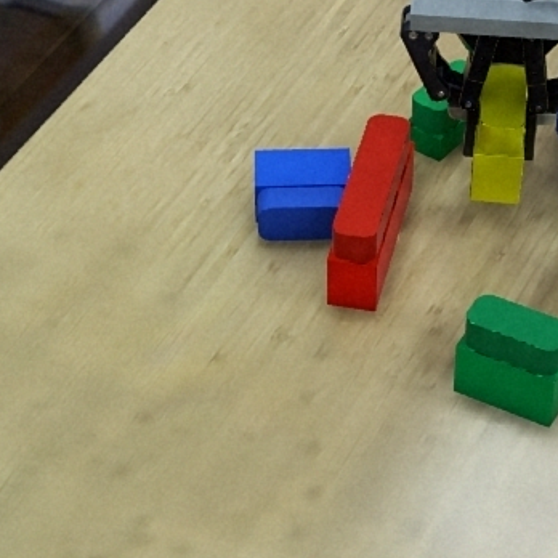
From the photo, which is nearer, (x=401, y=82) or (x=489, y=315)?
(x=489, y=315)

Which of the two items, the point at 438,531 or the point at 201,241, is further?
the point at 201,241

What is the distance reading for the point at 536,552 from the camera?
1.04m

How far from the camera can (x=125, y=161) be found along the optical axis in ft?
4.29

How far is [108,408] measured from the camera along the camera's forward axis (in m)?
1.13

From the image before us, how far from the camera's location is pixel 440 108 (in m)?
1.28

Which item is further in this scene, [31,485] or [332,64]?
[332,64]

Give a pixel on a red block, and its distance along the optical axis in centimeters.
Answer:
[367,262], 116.7 centimeters

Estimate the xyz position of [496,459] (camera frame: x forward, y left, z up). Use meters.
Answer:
(1.095, -0.126, -0.104)

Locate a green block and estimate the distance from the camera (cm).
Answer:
[502, 343], 109.2 cm

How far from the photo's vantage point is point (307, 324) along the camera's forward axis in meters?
1.18

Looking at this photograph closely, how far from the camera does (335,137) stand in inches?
52.10

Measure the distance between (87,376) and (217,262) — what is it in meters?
0.13

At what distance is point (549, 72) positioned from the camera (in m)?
1.37

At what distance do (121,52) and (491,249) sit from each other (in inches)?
13.41

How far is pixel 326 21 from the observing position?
142.8cm

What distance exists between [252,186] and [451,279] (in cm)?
16.0

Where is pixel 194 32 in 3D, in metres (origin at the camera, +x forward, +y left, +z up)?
(1.421, 0.063, 0.183)

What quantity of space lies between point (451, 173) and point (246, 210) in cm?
14.3
